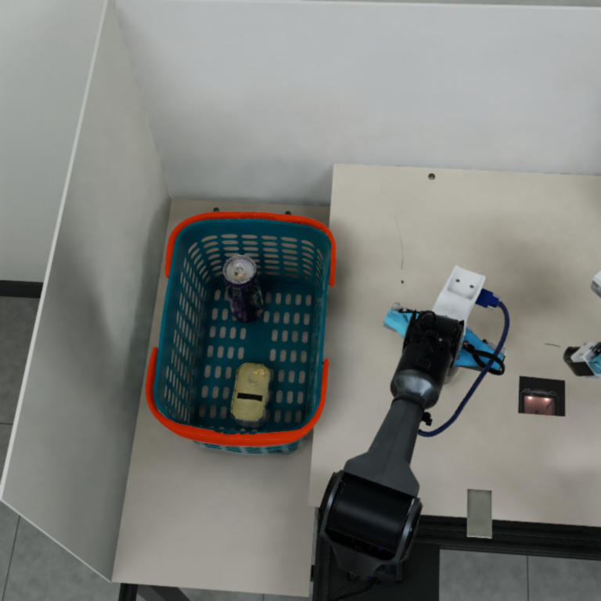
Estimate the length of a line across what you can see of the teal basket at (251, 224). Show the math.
Actual span ≈ 25.5 cm
Opposite edges: (161, 322), (323, 340)
Span in the image = √((323 - 161)² + (340 - 322)²) = 163 px
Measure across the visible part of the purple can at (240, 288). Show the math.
Actual span ≈ 5.6 cm
Opposite edges: (227, 292), (259, 285)
Span in the image = √((259 - 227)² + (292 - 285)²) = 33 px
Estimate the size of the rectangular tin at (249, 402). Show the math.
Actual span ≈ 10.6 cm
Opposite edges: (245, 426), (256, 363)
Span in the image = √((256 - 245)² + (426 - 363)²) = 64 px
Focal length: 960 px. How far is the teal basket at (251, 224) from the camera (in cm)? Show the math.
Depth = focal length · actual span / span in the image = 960 · 25.5 / 163 = 150.2 cm
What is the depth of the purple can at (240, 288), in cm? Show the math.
Depth = focal length · actual span / span in the image = 960 · 5.6 / 33 = 162.9 cm
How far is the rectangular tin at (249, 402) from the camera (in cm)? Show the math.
Depth = focal length · actual span / span in the image = 960 · 10.6 / 64 = 159.0 cm
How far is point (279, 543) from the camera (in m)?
1.531
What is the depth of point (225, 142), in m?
1.637
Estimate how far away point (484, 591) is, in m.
2.176
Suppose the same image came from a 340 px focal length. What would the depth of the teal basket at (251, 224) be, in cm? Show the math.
Depth = focal length · actual span / span in the image = 340 · 25.5 / 163 = 53.2 cm
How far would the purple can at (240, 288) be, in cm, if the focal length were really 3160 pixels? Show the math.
Depth = focal length · actual span / span in the image = 3160 · 5.6 / 33 = 536.2 cm
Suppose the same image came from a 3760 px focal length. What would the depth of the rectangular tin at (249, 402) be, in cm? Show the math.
Depth = focal length · actual span / span in the image = 3760 · 10.6 / 64 = 622.8 cm
